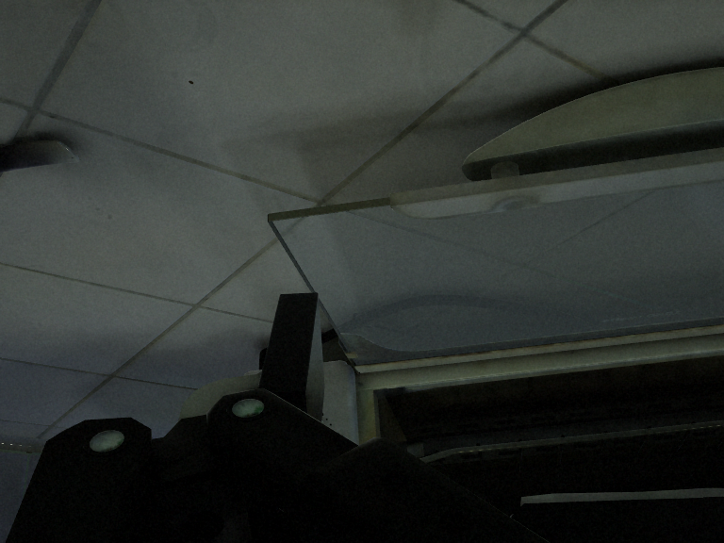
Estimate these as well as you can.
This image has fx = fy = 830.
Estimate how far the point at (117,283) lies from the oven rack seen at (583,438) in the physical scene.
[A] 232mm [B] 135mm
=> [A] 232mm
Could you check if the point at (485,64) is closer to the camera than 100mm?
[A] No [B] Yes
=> [A] No
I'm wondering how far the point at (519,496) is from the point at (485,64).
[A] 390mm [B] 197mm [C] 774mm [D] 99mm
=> [A] 390mm
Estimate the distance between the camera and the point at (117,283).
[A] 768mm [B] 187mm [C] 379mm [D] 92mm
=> [C] 379mm
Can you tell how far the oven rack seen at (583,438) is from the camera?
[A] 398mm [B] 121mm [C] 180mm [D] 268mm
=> [A] 398mm
